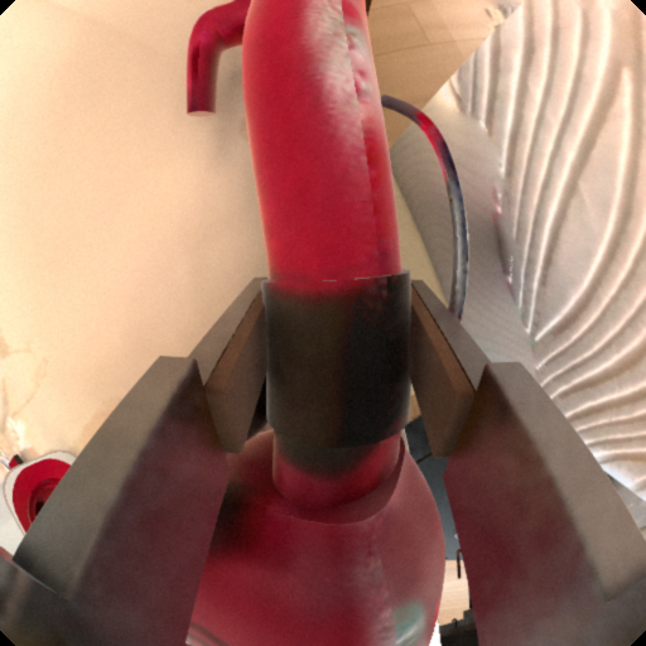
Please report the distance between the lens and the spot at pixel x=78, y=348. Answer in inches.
6.7 inches
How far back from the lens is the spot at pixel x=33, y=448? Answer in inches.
11.5 inches
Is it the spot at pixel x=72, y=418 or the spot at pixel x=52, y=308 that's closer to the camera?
The spot at pixel x=52, y=308
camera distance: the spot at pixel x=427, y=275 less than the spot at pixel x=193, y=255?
No
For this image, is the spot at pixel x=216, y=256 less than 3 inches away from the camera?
No
